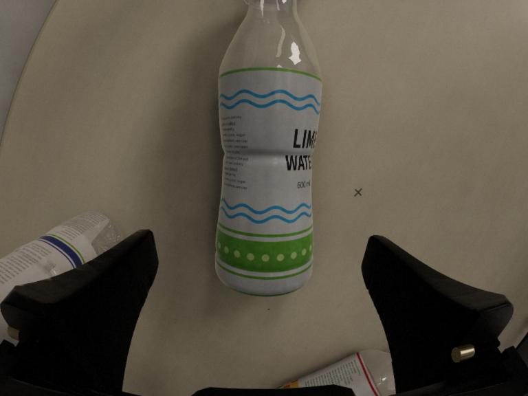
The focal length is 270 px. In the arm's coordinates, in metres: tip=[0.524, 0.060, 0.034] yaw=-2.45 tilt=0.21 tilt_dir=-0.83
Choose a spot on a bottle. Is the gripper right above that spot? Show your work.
Bottle: pixel (260, 198)
Where the gripper would land: (261, 225)
Gap right in the picture ≈ -0.001 m
Gap up in the picture ≈ 0.015 m
Picture right, in the arm's axes = (cos(yaw), sin(yaw)) = (cos(-2.45), sin(-2.45)) = (-0.770, -0.638)
Picture up, in the arm's axes = (-sin(yaw), cos(yaw)) = (0.638, -0.770)
Move = gap right × picture right + gap up × picture up = -0.001 × (-0.770, -0.638) + 0.015 × (0.638, -0.770) = (0.010, -0.011) m
New position = tip + move = (0.524, 0.060) + (0.010, -0.011) = (0.534, 0.049) m
Distance to move = √(0.010² + (-0.011)²) = 0.015 m
Lined up (within 0.02 m)? 0.015 < 0.02, so yes
